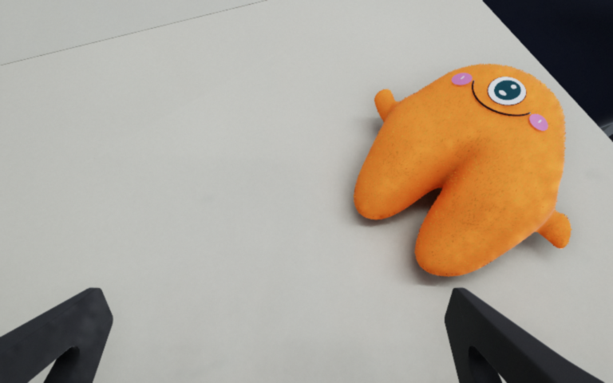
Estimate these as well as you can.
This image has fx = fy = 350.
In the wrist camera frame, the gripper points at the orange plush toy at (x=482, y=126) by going up.
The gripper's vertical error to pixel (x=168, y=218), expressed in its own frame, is 0.024 m down.
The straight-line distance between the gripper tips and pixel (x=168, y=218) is 0.102 m.
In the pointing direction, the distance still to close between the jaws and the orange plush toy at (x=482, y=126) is 0.072 m.
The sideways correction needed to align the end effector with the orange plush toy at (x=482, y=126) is 0.084 m right.
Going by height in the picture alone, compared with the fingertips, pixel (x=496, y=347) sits lower.
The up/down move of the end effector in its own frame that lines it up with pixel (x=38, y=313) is 0.049 m down.
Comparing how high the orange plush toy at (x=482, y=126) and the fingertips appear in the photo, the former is higher.
